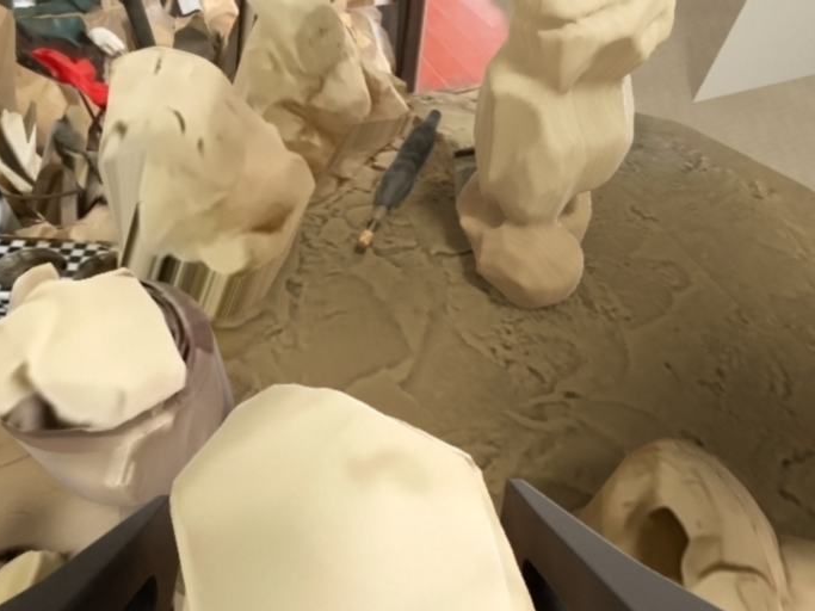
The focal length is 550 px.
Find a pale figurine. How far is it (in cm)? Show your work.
Position in the image: (517, 213)
Edges: (476, 111), (621, 162)
Size in the image = sqrt((621 - 476)**2 + (162 - 111)**2) = 154 px
Actual size ~ 8.0 cm
Distance from the camera = focal length * actual size / size in the image = 550 * 8.0 / 154 = 28.6 cm
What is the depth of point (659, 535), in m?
0.19
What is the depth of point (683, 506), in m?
0.20
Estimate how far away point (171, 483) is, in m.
0.25
